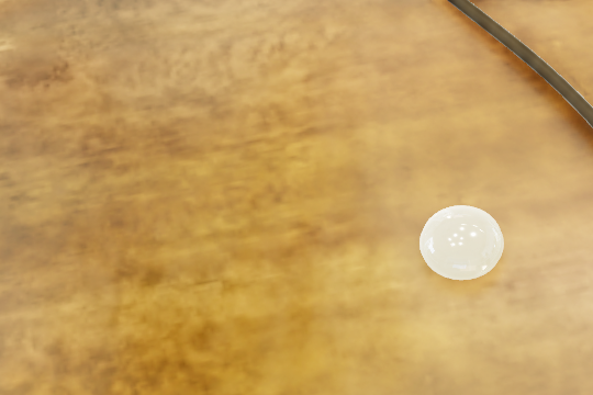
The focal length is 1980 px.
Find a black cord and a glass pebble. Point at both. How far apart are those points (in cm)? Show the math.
Black cord: pixel (472, 11), depth ≈ 55.9 cm
Glass pebble: pixel (473, 243), depth ≈ 50.3 cm
Gap across the image ≈ 6.5 cm
Depth gap = 55.9 − 50.3 = 5.6 cm
Straight-line distance = √(gap across the image² + depth gap²) = √(6.5² + 5.6²) = 8.6 cm
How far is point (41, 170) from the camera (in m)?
0.535
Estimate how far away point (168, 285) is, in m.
0.511
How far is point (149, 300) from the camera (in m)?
0.508
